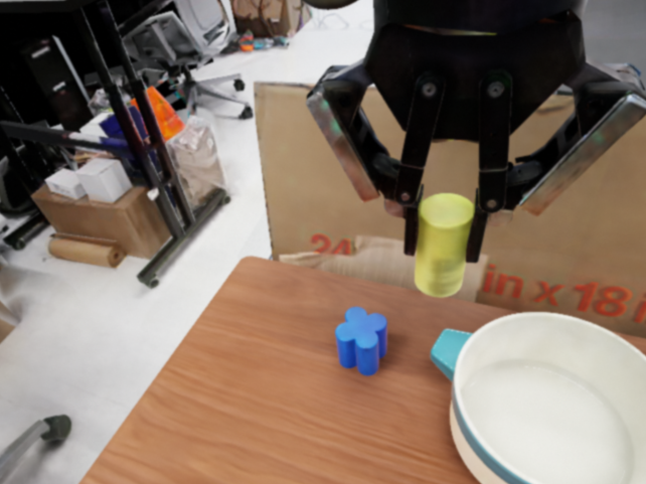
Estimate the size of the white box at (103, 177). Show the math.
Physical size ≈ 15.8 cm
Edge pixels: (92, 159), (117, 199)
Apparent size = sqrt((117 - 92)^2 + (199 - 159)^2) = 47 px
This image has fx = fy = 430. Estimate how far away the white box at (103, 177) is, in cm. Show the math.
Depth = focal length * physical size / apparent size = 430 * 15.8 / 47 = 144.6 cm
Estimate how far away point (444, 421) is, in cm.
31.9
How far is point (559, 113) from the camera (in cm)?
30.5
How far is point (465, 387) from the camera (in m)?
0.33
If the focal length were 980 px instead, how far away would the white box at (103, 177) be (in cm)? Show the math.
Depth = focal length * physical size / apparent size = 980 * 15.8 / 47 = 329.4 cm
